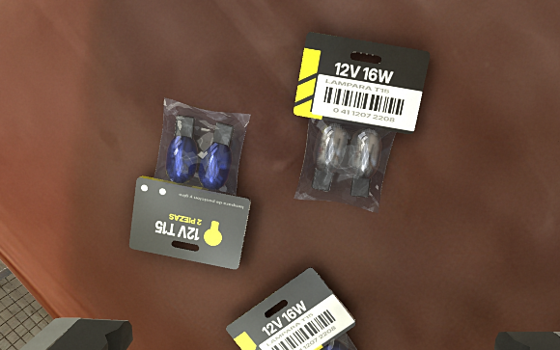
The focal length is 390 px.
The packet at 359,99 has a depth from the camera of 19 cm.
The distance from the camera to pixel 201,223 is 20 cm.
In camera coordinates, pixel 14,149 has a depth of 21 cm.
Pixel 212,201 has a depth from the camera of 20 cm.
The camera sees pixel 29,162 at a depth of 21 cm.
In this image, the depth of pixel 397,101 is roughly 18 cm.
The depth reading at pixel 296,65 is 19 cm.
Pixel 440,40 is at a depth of 19 cm.
